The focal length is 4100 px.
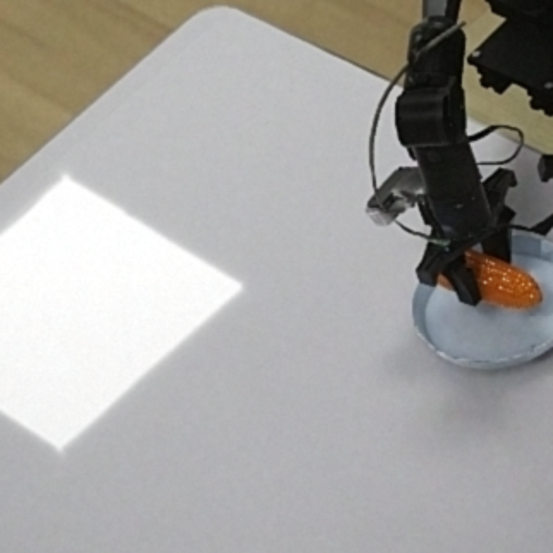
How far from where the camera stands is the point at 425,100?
13.197 ft

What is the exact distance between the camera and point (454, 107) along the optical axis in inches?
158.20

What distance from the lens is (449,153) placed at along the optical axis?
13.272ft

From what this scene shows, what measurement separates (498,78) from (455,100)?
50.6cm

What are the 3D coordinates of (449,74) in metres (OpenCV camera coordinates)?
(0.170, -0.199, 4.041)

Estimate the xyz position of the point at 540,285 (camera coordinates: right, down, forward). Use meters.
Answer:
(0.271, 0.010, 4.228)

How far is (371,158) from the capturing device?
13.292 ft

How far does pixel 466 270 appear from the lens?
413.6cm

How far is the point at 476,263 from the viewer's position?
417.1cm

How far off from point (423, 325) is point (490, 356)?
0.087 metres

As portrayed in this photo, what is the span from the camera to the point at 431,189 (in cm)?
408.3

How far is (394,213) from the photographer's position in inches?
162.69
